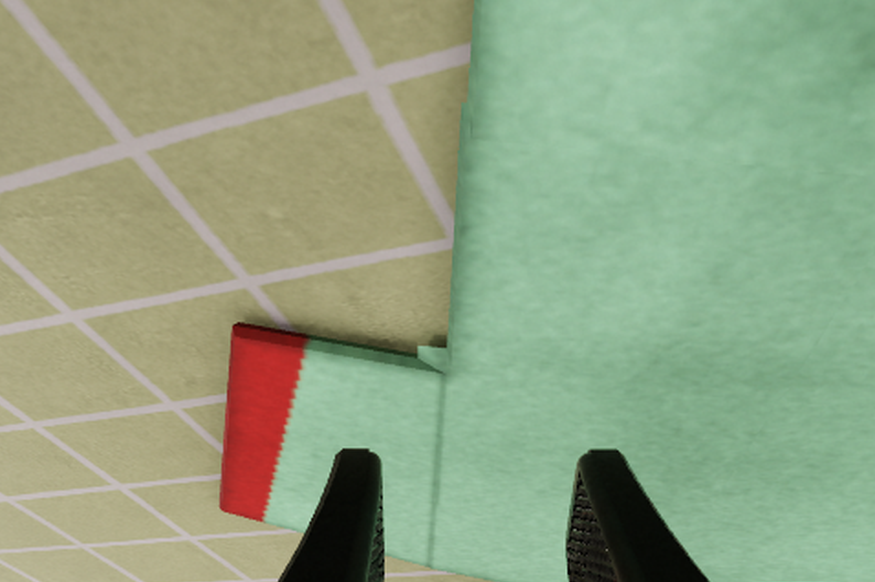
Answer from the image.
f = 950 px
Operator: How far ahead of your fingertips is the point at (248,229), counting only the way the gripper faces?
[a] 40 mm
[b] 59 mm
Robot: [b] 59 mm
Operator: Does the point at (248,229) appear on the right-hand side relative to the gripper?
[a] Yes
[b] No
Robot: [b] No
